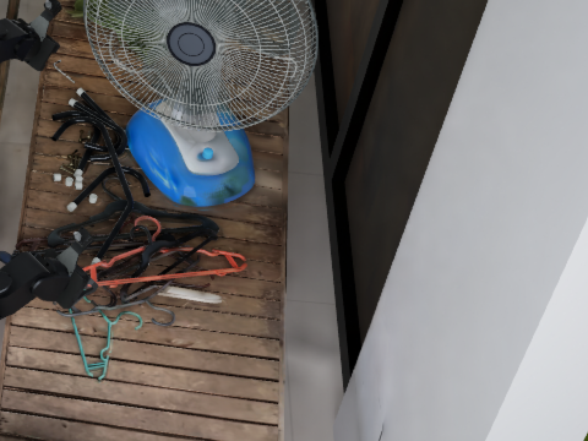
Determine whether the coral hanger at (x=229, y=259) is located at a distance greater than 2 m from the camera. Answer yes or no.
Yes.
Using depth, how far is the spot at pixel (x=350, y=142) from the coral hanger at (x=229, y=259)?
0.64 m.
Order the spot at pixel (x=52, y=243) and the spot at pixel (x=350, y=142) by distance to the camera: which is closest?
The spot at pixel (x=52, y=243).
